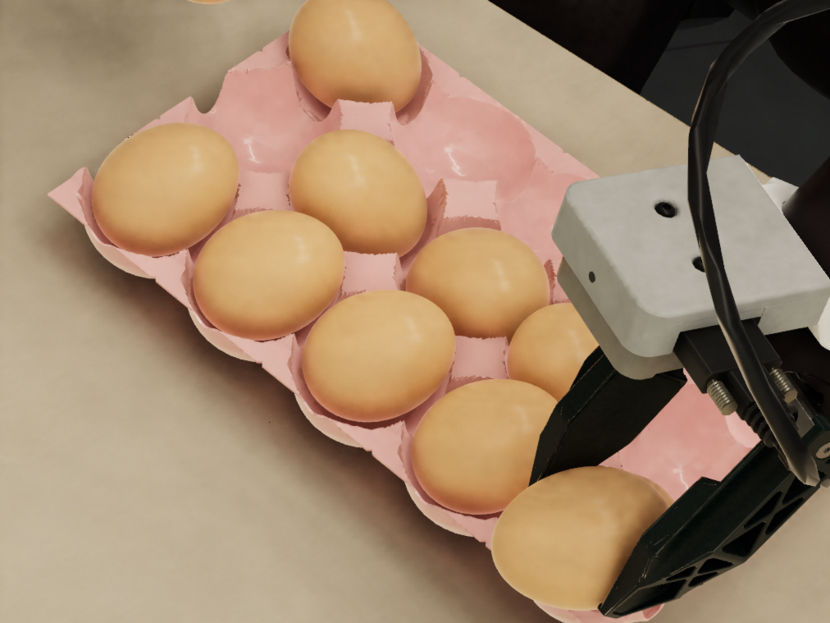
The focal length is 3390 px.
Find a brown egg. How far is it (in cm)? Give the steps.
Location: (363, 355)
Edges: (309, 389), (448, 319)
Size in the image = sqrt((448 - 309)^2 + (389 - 319)^2) = 156 px
True size: about 4.8 cm
Depth = focal length * true size / size in the image = 3390 * 4.8 / 156 = 104.3 cm
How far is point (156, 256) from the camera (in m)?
1.07
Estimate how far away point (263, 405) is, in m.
1.06
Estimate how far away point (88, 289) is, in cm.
108.2
